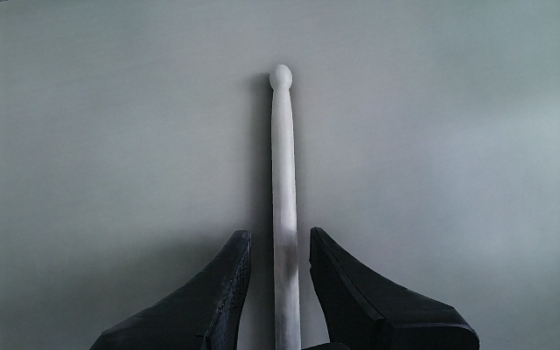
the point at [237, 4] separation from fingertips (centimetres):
18
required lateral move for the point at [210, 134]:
left
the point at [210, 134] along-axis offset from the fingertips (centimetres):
5
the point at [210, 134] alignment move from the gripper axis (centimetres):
4 left; 5 up
